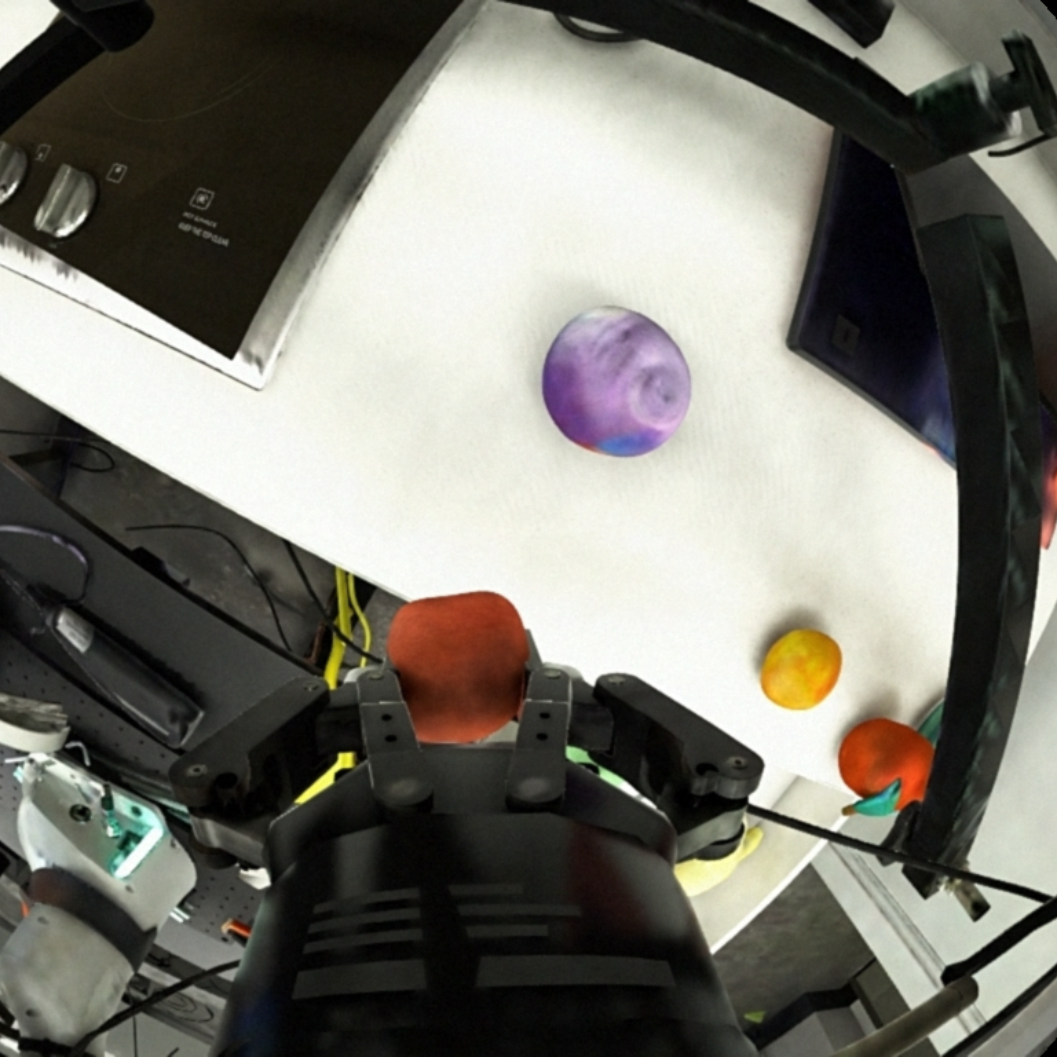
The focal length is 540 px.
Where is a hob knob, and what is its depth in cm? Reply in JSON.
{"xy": [0, 185], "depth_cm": 21.1}
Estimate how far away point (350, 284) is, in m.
0.247
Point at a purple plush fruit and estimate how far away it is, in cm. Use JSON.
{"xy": [610, 386], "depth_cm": 19.7}
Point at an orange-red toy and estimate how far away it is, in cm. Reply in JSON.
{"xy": [476, 683], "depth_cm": 15.2}
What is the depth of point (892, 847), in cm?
16.9
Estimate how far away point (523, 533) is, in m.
0.275
